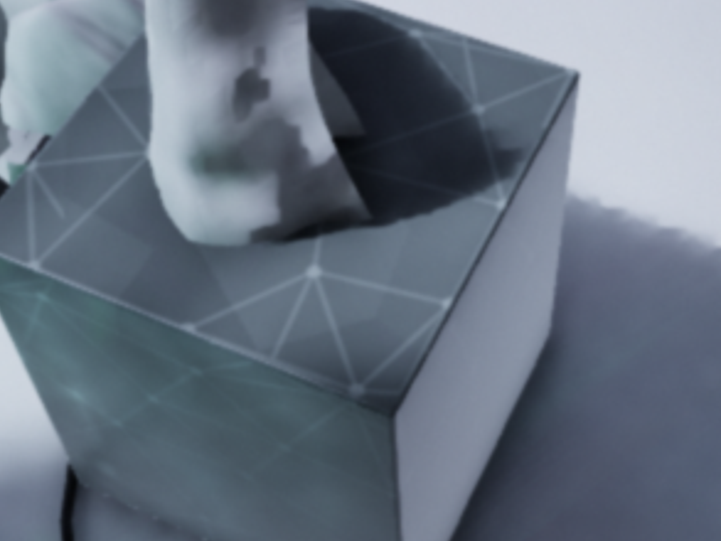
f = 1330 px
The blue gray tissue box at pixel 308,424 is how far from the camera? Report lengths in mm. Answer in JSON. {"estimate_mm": 301}
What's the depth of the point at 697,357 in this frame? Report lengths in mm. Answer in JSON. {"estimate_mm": 426}
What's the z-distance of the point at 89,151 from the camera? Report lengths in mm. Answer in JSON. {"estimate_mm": 326}
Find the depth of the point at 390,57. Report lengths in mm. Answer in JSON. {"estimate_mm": 339}
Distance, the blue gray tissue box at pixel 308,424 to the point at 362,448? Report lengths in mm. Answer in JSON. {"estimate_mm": 14}
